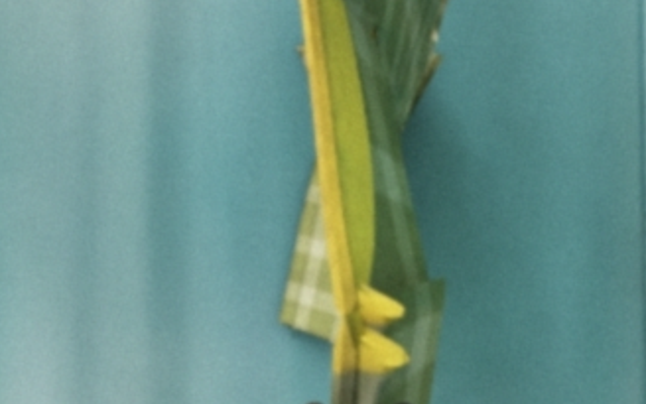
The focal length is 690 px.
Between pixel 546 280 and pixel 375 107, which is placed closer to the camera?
pixel 375 107

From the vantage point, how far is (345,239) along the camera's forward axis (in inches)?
5.29

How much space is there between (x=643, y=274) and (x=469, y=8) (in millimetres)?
261

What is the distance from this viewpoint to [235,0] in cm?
59.0

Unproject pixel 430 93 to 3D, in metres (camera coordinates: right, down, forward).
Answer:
(0.091, -0.091, 0.578)

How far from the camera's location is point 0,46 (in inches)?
23.62

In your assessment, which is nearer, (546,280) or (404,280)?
(404,280)

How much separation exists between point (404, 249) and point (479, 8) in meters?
0.45

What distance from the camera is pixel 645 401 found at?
1.779 feet

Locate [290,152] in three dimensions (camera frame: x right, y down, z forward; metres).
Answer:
(-0.027, -0.041, 0.581)

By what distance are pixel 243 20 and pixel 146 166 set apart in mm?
149

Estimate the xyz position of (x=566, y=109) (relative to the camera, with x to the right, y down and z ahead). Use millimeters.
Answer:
(203, -77, 571)

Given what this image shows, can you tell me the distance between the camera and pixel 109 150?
0.59m

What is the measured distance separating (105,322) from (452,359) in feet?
0.96

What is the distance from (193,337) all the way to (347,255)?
471 mm

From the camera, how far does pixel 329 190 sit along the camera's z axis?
139 millimetres

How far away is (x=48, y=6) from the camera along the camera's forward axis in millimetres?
599

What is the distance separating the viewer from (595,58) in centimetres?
57.0

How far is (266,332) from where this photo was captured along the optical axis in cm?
57.5

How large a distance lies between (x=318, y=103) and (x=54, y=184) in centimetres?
49.8

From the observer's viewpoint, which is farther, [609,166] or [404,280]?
[609,166]
